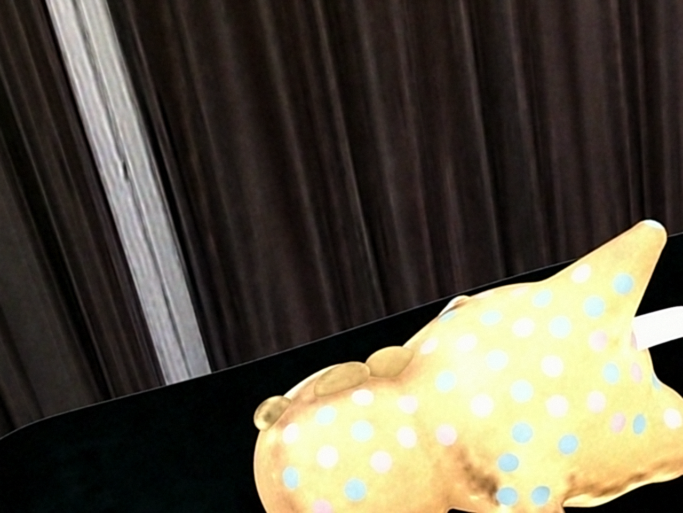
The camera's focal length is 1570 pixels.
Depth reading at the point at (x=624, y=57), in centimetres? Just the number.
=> 123
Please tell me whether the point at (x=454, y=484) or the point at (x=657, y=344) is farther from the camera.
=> point at (x=657, y=344)
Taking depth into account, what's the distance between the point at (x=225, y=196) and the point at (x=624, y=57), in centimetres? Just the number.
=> 33
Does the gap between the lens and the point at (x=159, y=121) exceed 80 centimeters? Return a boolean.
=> True
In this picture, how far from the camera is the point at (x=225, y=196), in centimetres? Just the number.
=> 126
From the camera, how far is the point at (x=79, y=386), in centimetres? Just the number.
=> 114
